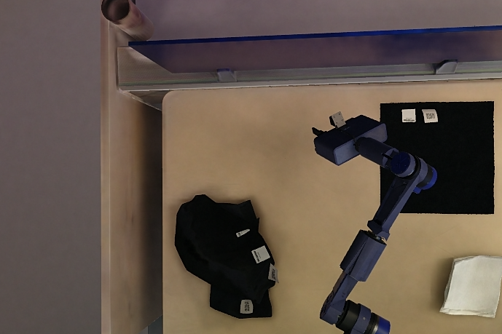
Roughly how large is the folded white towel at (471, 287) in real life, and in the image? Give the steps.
Physical size ≈ 16.4 cm
Edges: (467, 314), (477, 255)
Size in the image = √((477 - 467)² + (314 - 255)²) = 60 px
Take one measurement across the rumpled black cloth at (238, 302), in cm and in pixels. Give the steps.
Physical size ≈ 17.6 cm
Edges: (209, 300), (270, 305)
Size in the image = √((270 - 209)² + (305 - 300)²) = 61 px
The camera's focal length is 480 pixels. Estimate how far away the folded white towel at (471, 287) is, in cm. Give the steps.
Depth = focal length × physical size / size in the image = 480 × 16.4 / 60 = 131.2 cm
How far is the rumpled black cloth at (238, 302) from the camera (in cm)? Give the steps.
Depth = focal length × physical size / size in the image = 480 × 17.6 / 61 = 138.5 cm
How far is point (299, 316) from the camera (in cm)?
136.1
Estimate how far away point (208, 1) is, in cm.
147.7
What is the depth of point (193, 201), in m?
1.349
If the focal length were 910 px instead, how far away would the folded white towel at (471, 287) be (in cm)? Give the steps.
Depth = focal length × physical size / size in the image = 910 × 16.4 / 60 = 248.7 cm
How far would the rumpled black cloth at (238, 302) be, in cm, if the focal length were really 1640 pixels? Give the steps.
Depth = focal length × physical size / size in the image = 1640 × 17.6 / 61 = 473.2 cm
